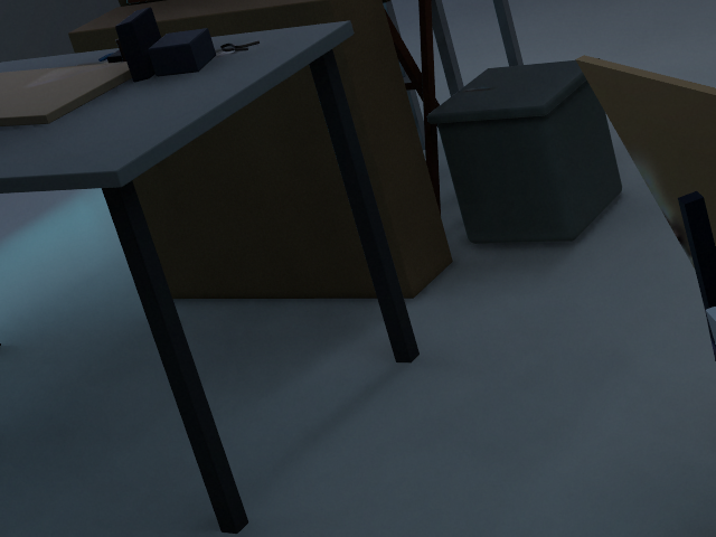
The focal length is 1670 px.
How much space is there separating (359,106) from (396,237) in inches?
12.64

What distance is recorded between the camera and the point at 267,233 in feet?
13.158

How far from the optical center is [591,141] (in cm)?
397.1

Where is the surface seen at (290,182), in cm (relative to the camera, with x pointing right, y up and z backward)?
(-15.8, 20.0, -390.0)

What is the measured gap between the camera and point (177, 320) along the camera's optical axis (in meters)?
2.937

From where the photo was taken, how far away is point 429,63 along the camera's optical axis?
401.7cm

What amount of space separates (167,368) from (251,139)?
1061 millimetres

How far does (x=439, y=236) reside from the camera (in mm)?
3955

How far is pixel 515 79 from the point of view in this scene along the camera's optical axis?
401.6cm

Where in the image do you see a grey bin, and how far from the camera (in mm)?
[533, 173], 3875 mm

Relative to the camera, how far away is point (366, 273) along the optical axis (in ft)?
12.808

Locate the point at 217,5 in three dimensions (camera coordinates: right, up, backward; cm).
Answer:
(-32.6, 61.2, -387.6)

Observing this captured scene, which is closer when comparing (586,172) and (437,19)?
(586,172)

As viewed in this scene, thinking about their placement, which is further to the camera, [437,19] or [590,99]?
[437,19]

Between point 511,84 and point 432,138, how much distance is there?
0.229 metres

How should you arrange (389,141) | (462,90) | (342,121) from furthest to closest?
(462,90) > (389,141) > (342,121)

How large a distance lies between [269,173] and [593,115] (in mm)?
787

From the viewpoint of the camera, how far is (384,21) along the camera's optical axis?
3.777 meters
